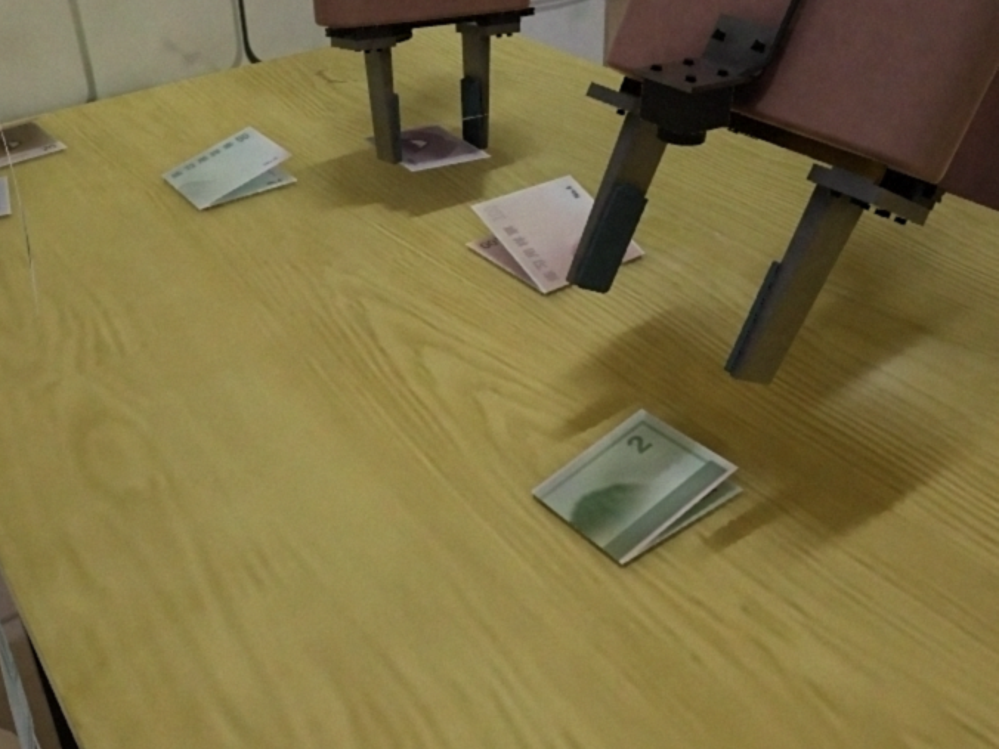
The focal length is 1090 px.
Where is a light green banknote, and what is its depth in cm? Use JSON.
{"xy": [210, 179], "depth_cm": 73.9}
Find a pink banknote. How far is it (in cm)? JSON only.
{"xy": [519, 247], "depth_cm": 62.1}
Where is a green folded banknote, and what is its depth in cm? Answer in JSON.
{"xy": [624, 508], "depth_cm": 44.0}
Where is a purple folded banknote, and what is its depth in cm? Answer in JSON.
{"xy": [430, 151], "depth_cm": 70.3}
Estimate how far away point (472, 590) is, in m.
0.41
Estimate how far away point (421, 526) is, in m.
0.44
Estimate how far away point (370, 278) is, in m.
0.63
